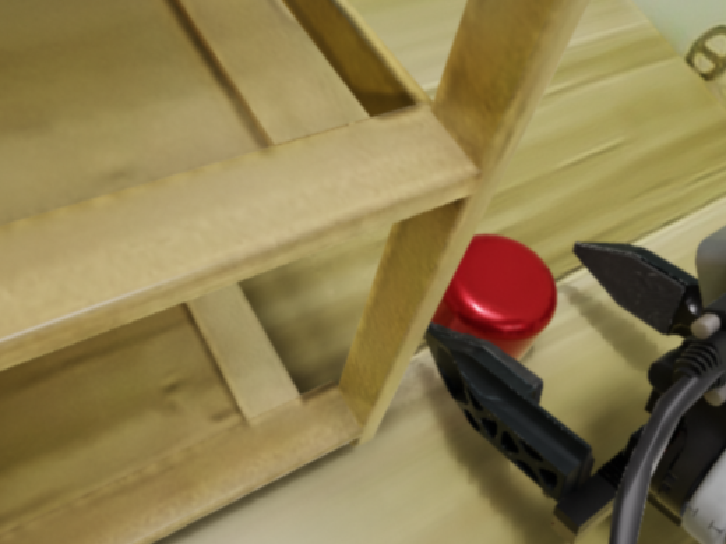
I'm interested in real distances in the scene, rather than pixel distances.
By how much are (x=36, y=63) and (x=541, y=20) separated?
97 millimetres

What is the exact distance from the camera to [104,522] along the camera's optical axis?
213mm

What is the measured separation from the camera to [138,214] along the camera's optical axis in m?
0.116

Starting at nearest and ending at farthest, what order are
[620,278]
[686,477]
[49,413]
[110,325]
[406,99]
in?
[110,325], [406,99], [686,477], [49,413], [620,278]

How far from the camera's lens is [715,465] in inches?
7.68

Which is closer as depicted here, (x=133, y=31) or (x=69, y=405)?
(x=133, y=31)

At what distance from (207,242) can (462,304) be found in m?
0.164

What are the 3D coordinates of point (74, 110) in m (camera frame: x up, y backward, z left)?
(0.031, -0.129, 0.055)

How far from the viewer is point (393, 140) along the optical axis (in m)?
0.137

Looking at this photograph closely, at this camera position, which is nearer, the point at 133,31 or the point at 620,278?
the point at 133,31

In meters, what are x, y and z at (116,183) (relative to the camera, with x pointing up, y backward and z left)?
(0.016, -0.122, 0.045)

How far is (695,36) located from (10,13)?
1.555ft

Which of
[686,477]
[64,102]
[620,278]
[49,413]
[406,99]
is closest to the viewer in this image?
[64,102]

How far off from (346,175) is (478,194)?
0.032 meters

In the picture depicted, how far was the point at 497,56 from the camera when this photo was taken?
12.1 cm

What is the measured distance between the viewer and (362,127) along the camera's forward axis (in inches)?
5.42

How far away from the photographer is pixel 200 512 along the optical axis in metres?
0.221

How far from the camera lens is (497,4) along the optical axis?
11.7cm

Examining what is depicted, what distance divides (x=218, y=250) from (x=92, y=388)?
0.150 meters

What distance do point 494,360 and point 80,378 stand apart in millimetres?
147

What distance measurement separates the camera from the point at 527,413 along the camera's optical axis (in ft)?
0.716

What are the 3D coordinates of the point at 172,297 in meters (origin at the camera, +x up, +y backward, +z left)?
(-0.004, -0.111, 0.032)

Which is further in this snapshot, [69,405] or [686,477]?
[69,405]
